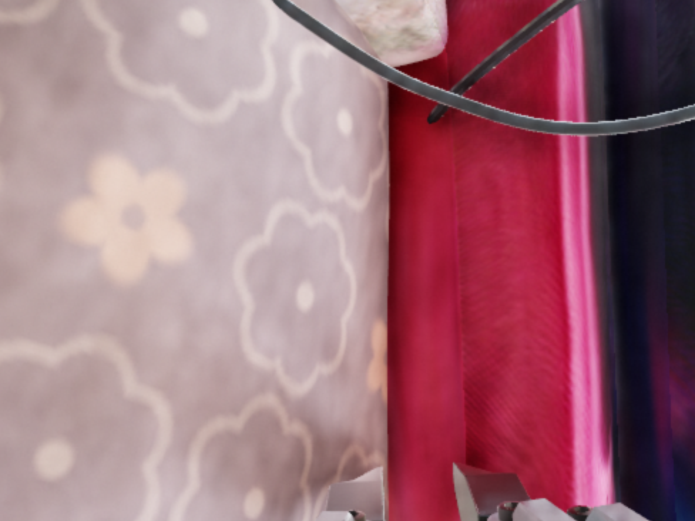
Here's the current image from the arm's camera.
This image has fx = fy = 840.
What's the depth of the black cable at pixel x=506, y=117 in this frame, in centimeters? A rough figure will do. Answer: 22 centimeters
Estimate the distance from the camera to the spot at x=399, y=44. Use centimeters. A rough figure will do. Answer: 23 centimeters
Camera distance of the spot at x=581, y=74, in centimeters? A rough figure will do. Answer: 24 centimeters
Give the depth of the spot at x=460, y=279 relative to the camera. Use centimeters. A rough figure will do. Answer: 23 centimeters
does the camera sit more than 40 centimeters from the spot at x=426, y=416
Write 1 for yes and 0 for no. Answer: 0
